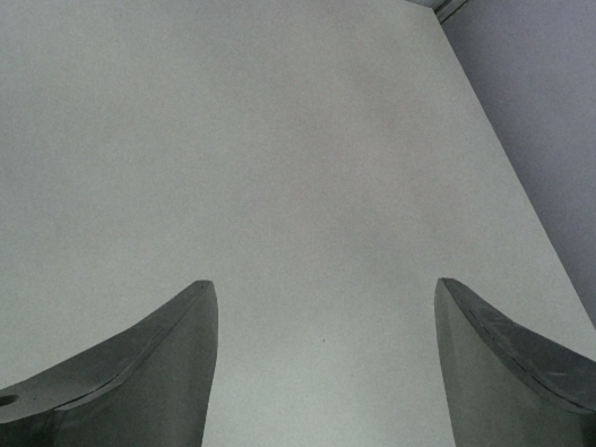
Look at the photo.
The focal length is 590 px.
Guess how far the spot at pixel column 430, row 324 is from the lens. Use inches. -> 21.6
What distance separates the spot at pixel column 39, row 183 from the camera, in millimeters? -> 379
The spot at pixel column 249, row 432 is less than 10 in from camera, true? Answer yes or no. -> No
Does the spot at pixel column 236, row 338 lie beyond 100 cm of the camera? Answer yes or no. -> No
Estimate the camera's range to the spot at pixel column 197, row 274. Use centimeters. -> 42.0
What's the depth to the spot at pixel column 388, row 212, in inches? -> 23.0
